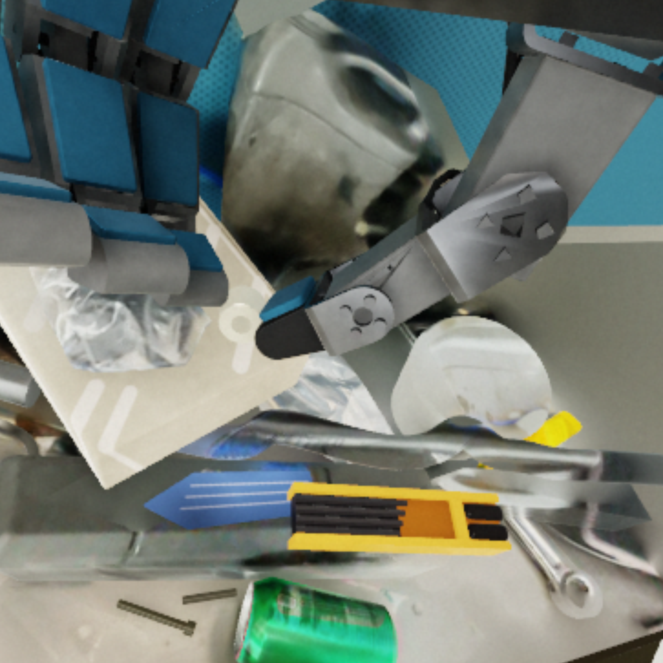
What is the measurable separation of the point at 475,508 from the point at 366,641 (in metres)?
0.118

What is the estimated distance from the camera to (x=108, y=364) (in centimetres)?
18.7

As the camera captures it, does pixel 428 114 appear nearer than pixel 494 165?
No

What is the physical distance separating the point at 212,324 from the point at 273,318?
90 mm

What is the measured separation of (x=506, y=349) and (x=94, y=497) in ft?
1.277

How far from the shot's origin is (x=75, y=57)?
14.4cm

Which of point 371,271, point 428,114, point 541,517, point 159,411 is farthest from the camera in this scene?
point 428,114

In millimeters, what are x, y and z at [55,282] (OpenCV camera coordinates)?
(-138, -20, 206)

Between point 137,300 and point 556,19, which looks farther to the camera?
point 137,300

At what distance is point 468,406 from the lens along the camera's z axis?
394mm

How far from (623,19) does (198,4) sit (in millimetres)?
116

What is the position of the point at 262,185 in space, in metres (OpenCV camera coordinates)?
(-0.061, -0.104, 0.379)

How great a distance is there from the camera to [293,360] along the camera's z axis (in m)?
0.241

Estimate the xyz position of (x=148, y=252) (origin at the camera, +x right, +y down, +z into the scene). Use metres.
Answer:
(-0.051, -0.018, 0.119)

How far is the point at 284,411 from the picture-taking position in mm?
285

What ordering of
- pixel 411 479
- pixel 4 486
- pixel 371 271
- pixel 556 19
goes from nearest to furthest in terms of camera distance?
pixel 556 19
pixel 371 271
pixel 4 486
pixel 411 479

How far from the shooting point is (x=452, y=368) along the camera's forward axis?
41.9cm

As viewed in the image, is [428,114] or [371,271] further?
[428,114]

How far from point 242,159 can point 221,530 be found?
0.293m

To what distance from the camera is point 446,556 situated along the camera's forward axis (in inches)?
11.08

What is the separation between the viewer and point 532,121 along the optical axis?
0.117 m

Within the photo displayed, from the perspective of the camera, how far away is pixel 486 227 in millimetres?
123

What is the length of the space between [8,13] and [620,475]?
41.5cm
